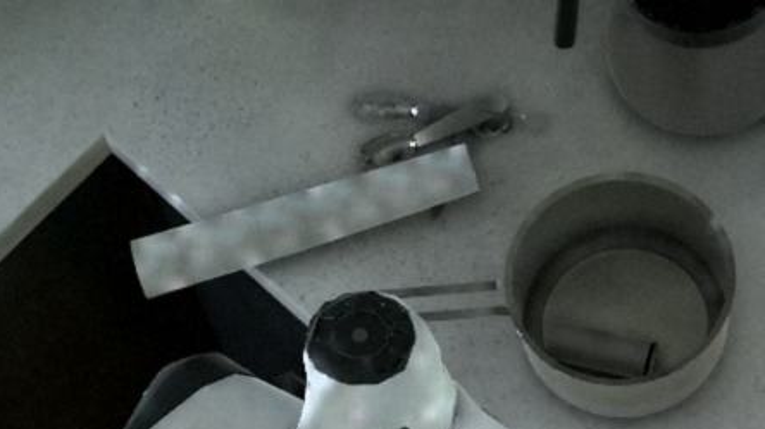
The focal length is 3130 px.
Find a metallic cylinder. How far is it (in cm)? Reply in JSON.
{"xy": [591, 347], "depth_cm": 239.3}
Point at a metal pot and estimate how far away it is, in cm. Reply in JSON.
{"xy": [634, 240], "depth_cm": 244.8}
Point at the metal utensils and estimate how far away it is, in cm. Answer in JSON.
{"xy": [398, 147], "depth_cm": 250.9}
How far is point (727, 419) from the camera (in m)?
2.39
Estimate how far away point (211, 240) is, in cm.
247.2
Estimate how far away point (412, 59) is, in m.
2.54
